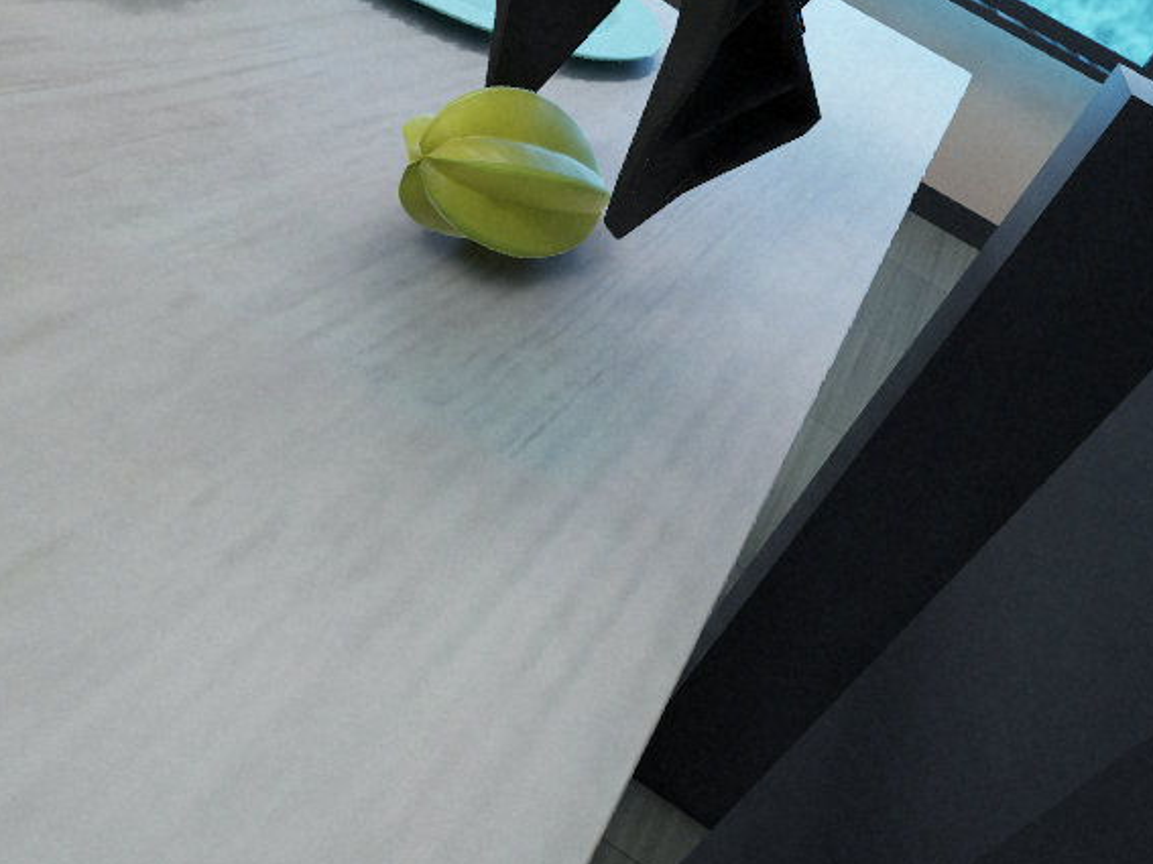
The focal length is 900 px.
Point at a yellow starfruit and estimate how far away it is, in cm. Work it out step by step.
Pixel: (543, 167)
Edge pixels: (481, 243), (529, 91)
Size in pixels = √((529 - 481)² + (243 - 91)²) = 159 px
Physical size ≈ 5.7 cm
Depth = focal length × physical size / size in pixels = 900 × 5.7 / 159 = 32.3 cm
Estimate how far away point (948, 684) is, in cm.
28.7
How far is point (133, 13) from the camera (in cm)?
37.3
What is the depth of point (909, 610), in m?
0.795
